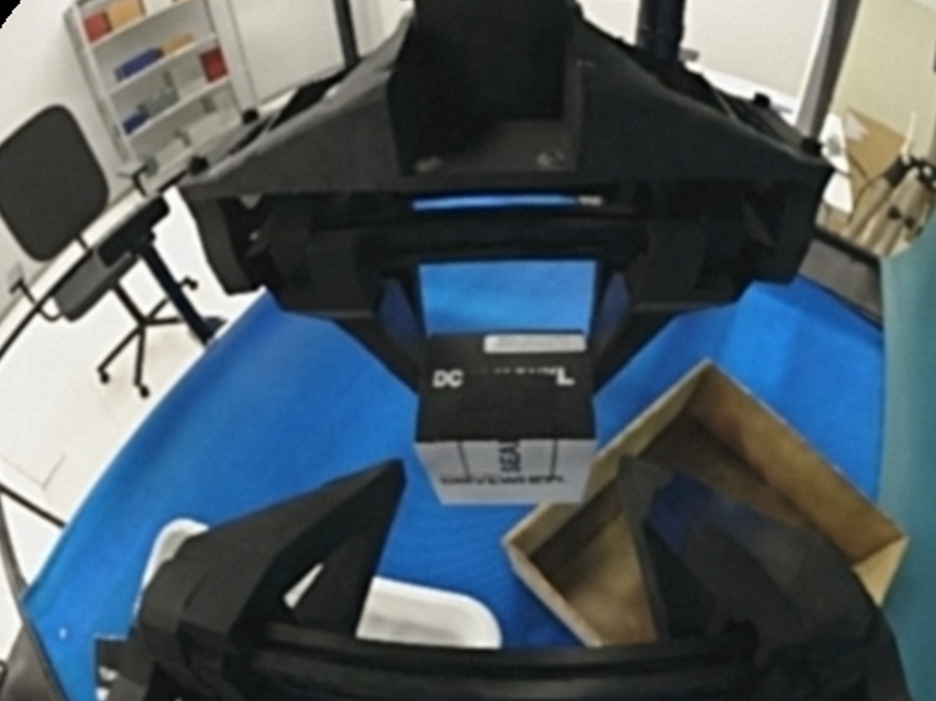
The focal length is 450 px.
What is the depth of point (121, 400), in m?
1.28
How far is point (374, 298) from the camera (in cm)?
10.3
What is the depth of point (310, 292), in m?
0.10
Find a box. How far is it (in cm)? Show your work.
Position in the image: (479, 442)
Edge pixels: (415, 416), (596, 416)
Span in pixels = 596 - 415 = 181 px
Real span: about 5.8 cm
Distance from the camera = focal length * real span / span in pixels = 450 * 5.8 / 181 = 14.4 cm
